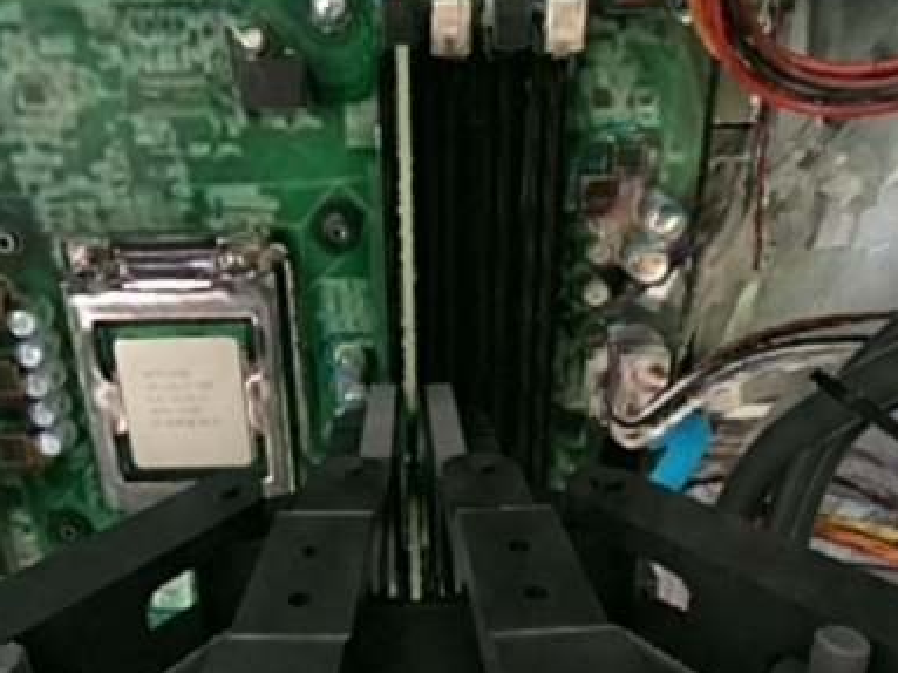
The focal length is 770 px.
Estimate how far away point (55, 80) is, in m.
0.16
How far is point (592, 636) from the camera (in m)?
0.07
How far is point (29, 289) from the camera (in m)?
0.18
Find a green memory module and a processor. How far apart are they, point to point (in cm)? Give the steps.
Green memory module: pixel (404, 102), depth ≈ 12.4 cm
Processor: pixel (181, 369), depth ≈ 17.8 cm
Gap in the image plane ≈ 6.5 cm
Depth gap = 17.8 - 12.4 = 5.4 cm
Straight-line distance = sqrt(gap in the image plane^2 + depth gap^2) = sqrt(6.5^2 + 5.4^2) = 8.5 cm
